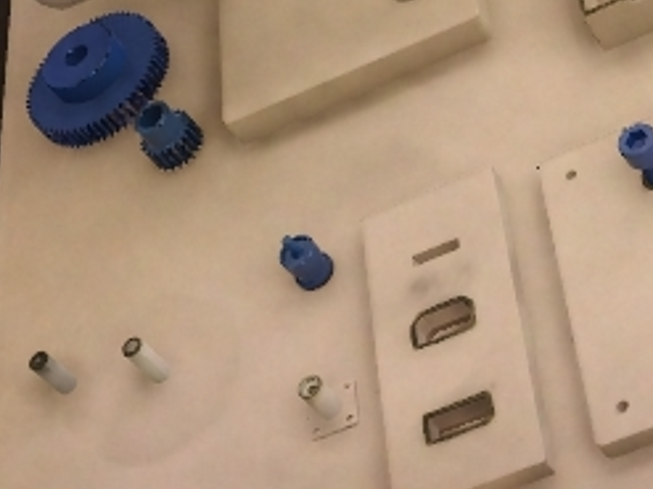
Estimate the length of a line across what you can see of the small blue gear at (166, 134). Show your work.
Physical size ≈ 2.7 cm
Opposite edges: (140, 108), (190, 158)
Size in pixels = √((190 − 140)² + (158 − 108)²) = 71 px
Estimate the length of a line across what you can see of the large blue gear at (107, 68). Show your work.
Physical size ≈ 6.2 cm
Opposite edges: (42, 134), (152, 24)
Size in pixels = √((152 − 42)² + (134 − 24)²) = 156 px
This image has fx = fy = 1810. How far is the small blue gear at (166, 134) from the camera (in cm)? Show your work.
Distance from the camera = focal length × physical size / size in pixels = 1810 × 2.7 / 71 = 68.8 cm
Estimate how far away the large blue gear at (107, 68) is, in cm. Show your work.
Distance from the camera = focal length × physical size / size in pixels = 1810 × 6.2 / 156 = 71.9 cm
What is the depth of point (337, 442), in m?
0.575
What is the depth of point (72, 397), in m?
0.637
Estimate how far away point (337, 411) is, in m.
0.579
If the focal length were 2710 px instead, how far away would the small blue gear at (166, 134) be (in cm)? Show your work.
Distance from the camera = focal length × physical size / size in pixels = 2710 × 2.7 / 71 = 103.1 cm
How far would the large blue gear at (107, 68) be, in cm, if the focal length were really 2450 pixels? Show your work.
Distance from the camera = focal length × physical size / size in pixels = 2450 × 6.2 / 156 = 97.4 cm
